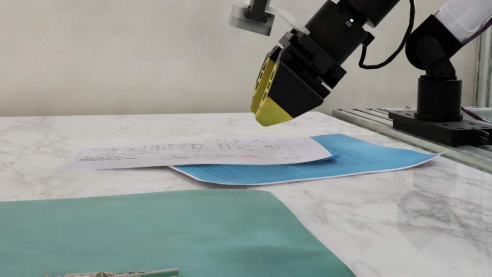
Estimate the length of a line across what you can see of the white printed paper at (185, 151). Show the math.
Actual size ≈ 29.7 cm
Edges: (72, 155), (325, 148)
Size in the image = √((325 - 72)² + (155 - 148)²) = 253 px
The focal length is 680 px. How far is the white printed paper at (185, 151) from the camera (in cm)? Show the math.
Depth = focal length × actual size / size in the image = 680 × 29.7 / 253 = 79.8 cm
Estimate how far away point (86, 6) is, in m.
1.161
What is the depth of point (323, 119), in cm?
112.4
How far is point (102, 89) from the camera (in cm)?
118.9
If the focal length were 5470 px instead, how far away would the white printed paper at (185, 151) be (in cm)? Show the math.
Depth = focal length × actual size / size in the image = 5470 × 29.7 / 253 = 642.1 cm
